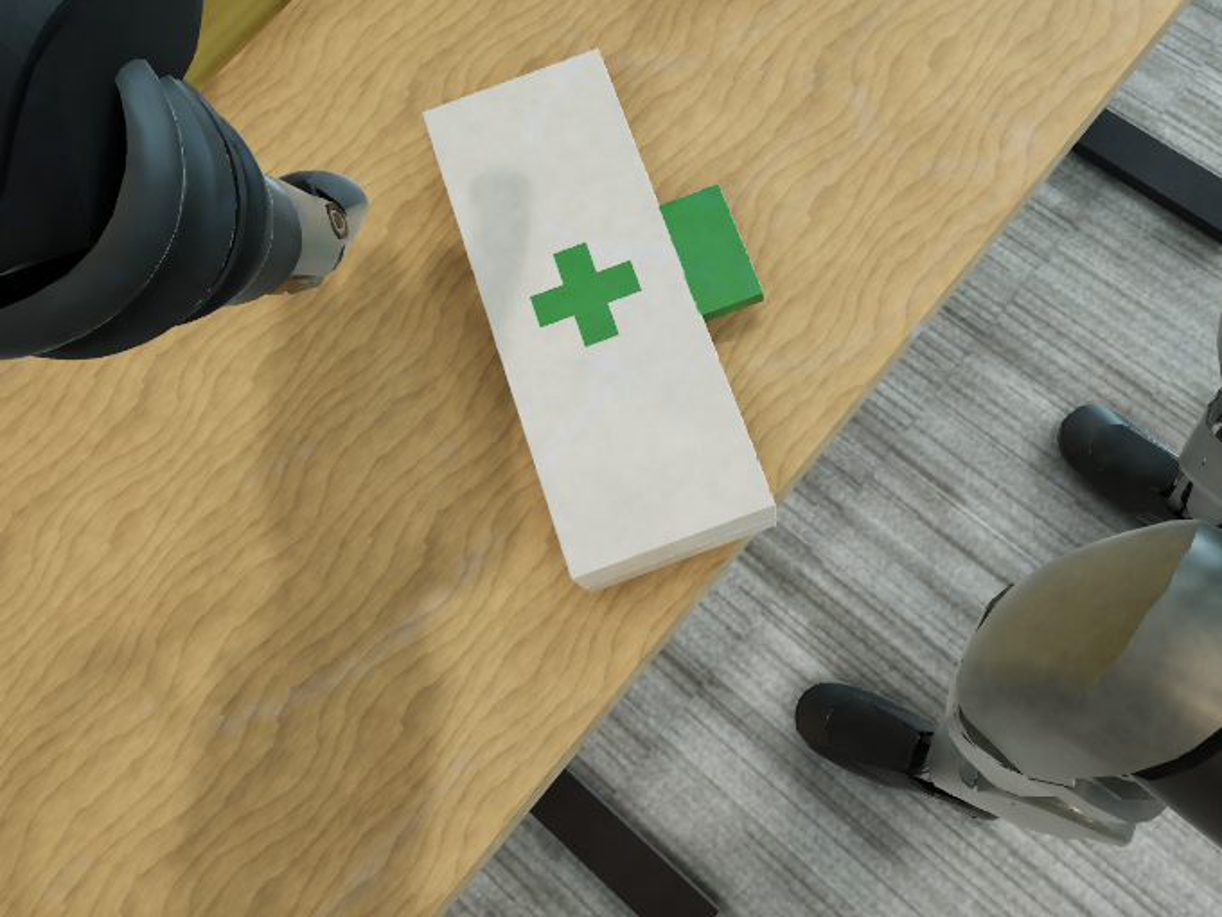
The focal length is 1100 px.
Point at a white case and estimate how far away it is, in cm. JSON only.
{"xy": [584, 315], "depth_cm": 30.5}
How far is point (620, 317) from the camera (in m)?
0.303
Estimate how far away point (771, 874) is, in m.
0.995
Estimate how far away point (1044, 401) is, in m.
1.094
